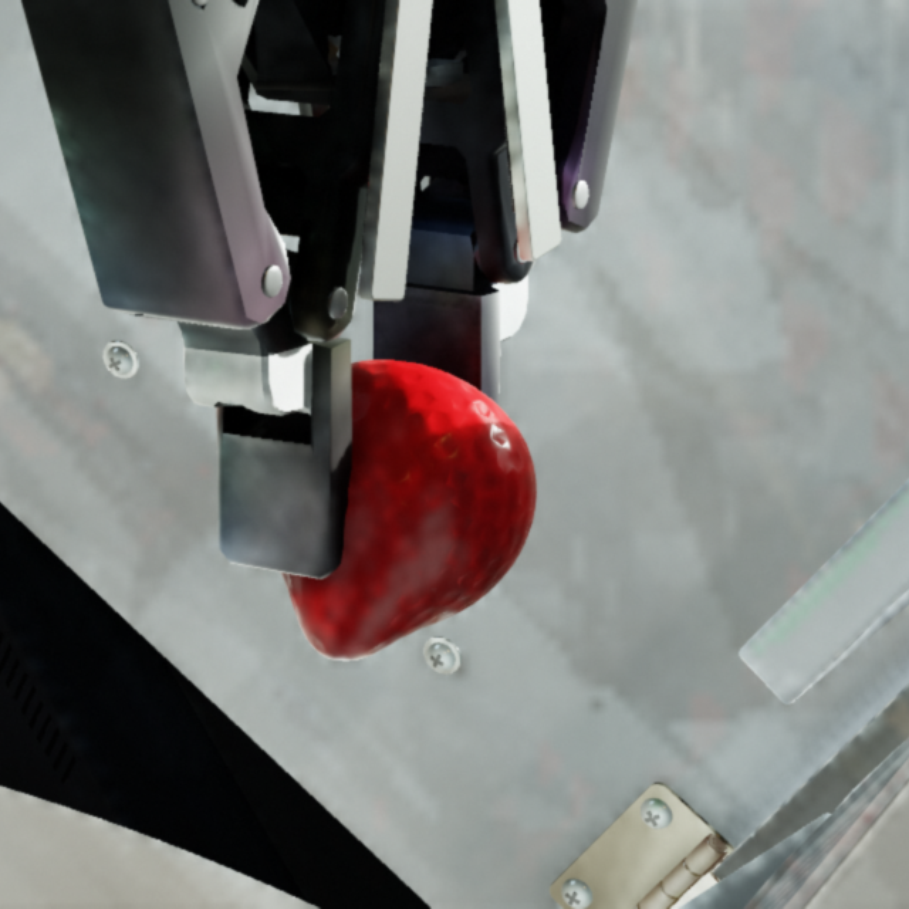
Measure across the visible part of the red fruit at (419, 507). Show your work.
Physical span ≈ 4.6 cm
Endpoints: (369, 656), (463, 380)
Span in the image = √((463 − 369)² + (656 − 380)²) = 292 px
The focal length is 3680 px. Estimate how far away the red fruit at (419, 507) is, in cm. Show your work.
Depth = focal length × physical span / span in the image = 3680 × 4.6 / 292 = 58.0 cm
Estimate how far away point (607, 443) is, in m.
0.771
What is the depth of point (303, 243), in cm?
55.2
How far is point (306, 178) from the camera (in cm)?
55.2
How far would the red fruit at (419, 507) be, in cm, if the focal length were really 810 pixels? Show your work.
Depth = focal length × physical span / span in the image = 810 × 4.6 / 292 = 12.8 cm
